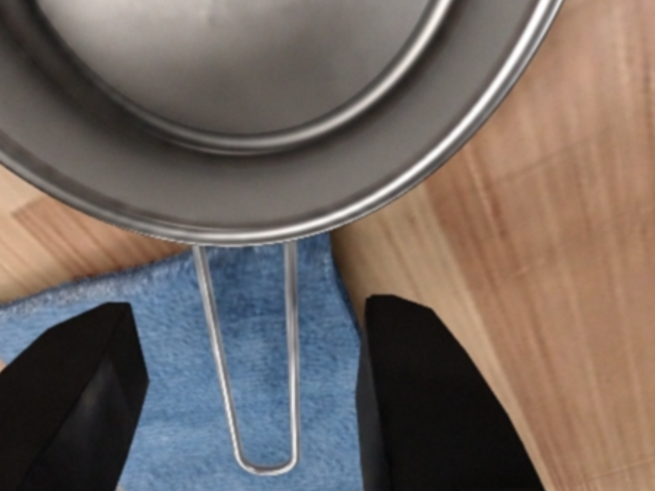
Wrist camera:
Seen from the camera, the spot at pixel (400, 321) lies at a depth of 74 millimeters.
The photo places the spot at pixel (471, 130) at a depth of 71 millimeters.
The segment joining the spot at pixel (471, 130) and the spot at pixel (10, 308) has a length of 119 millimeters.
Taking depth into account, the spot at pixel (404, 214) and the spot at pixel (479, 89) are 46 millimeters apart.
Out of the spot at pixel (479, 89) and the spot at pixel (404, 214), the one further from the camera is the spot at pixel (404, 214).
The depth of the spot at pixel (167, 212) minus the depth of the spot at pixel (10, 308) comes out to -36 millimeters.
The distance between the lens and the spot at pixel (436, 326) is 73 millimeters.
